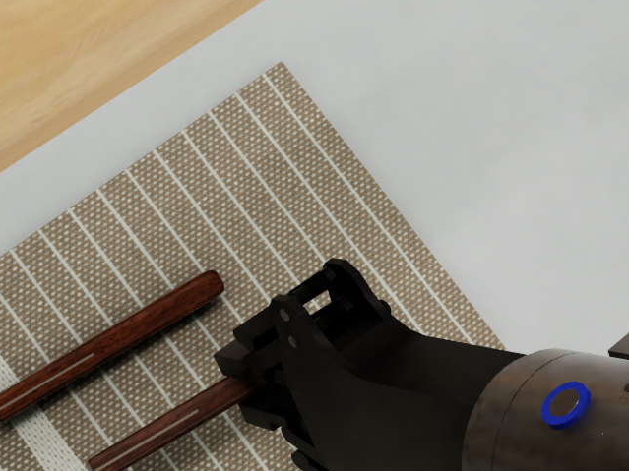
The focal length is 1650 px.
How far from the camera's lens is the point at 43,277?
1.959ft

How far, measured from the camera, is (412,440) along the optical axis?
47.3 centimetres

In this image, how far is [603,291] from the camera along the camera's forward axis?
63.9 cm

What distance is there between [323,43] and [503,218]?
0.098 metres

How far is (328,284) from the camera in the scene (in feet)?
1.648

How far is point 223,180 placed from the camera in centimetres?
61.9

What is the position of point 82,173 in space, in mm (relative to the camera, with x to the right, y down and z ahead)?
(-86, -23, 613)

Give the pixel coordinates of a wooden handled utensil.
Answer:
(202,293)

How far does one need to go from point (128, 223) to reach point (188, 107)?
5.2 centimetres

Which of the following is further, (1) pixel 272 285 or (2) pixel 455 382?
(1) pixel 272 285

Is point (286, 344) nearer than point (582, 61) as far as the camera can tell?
Yes

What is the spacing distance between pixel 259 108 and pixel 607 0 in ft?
0.506

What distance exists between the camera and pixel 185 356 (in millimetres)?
599

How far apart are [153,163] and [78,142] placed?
0.029 meters

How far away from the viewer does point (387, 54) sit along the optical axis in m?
0.647

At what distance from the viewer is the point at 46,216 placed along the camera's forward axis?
606 millimetres

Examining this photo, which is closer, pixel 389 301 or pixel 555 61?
pixel 389 301

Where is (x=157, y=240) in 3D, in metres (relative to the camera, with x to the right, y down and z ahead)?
(-0.058, 0.002, 0.608)
